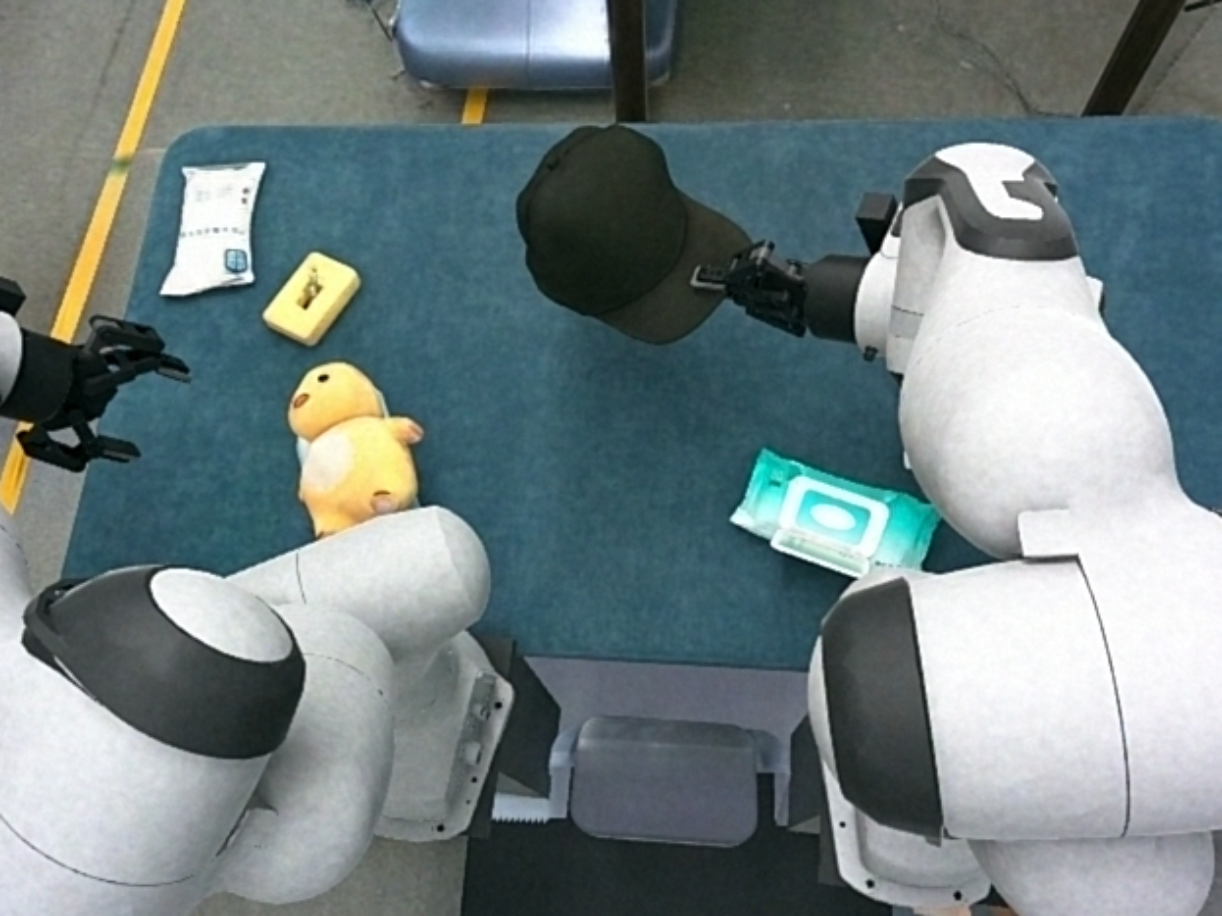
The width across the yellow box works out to 7.8 centimetres.
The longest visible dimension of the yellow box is 11.3 centimetres.
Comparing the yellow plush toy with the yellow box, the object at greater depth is the yellow box.
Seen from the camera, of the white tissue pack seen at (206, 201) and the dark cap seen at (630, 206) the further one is the white tissue pack.
